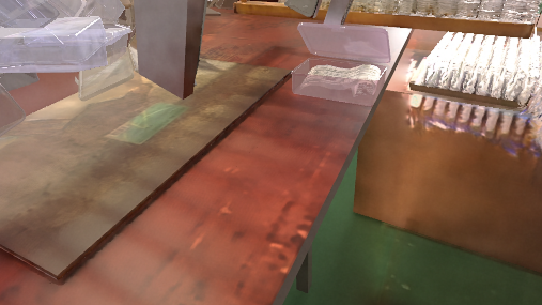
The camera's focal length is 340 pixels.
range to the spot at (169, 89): 0.093 m.
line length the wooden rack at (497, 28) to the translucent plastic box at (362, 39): 0.277 m.
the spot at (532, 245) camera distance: 1.077 m.
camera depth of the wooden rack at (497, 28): 0.463 m.
